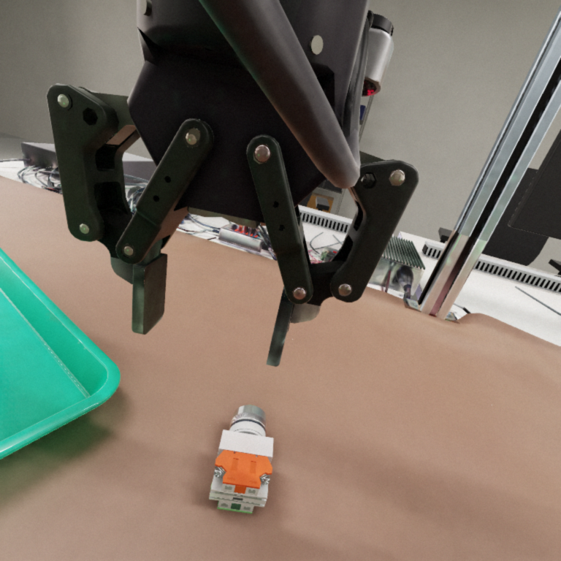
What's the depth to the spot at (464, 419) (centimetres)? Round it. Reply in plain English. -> 31 centimeters from the camera.
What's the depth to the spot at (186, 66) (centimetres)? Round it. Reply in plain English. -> 10 centimeters from the camera.
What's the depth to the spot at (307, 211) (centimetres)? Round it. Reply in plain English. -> 92 centimeters from the camera.
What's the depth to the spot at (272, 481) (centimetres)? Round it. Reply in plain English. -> 21 centimeters from the camera.
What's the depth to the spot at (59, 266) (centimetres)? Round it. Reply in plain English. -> 40 centimeters from the camera.
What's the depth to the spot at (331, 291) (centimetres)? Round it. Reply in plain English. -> 13 centimeters from the camera.
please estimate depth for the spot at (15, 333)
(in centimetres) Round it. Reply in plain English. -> Approximately 28 centimeters.
